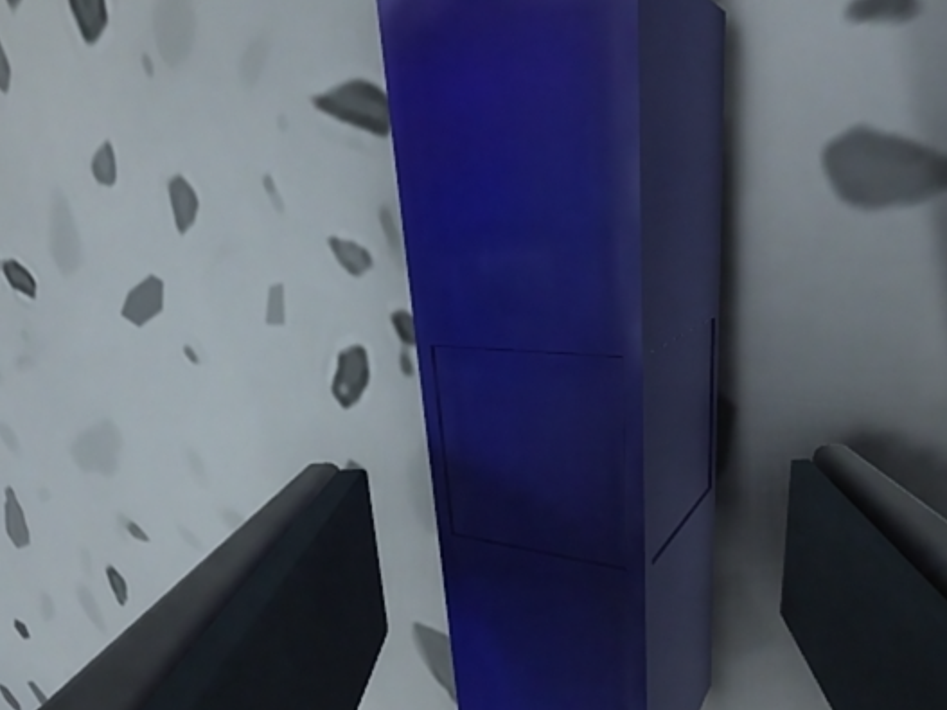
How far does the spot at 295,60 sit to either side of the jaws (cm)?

left 4.6 centimetres

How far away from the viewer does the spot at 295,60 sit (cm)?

about 11.7 centimetres

